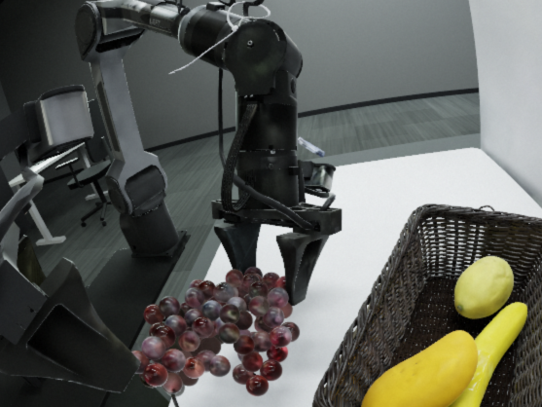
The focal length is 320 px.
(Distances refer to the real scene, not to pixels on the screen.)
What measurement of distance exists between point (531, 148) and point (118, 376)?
66.1 cm

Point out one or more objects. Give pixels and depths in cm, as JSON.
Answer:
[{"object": "pale yellow oval fruit", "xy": [484, 281], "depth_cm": 27.2}, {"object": "yellow orange mango", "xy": [443, 364], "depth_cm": 20.2}]

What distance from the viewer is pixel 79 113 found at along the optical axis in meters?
0.13

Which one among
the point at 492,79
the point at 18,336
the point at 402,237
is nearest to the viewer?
the point at 18,336

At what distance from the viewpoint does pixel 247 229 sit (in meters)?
0.33

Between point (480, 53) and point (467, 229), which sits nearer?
point (467, 229)

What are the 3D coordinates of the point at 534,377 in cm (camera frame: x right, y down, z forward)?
(22.4, 14.9, 18.3)

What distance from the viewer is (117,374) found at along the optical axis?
0.13m

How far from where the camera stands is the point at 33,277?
159mm

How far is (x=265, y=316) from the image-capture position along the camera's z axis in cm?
26.5

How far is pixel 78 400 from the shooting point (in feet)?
1.01

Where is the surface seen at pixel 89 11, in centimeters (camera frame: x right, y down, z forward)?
(-22.5, -23.6, 30.7)

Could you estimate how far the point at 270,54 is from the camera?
9.62 inches

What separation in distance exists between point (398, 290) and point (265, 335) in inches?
5.69

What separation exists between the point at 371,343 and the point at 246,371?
111 mm

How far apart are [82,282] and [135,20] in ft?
1.08

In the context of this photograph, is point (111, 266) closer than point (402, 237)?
No

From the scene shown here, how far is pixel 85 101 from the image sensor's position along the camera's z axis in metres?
0.13
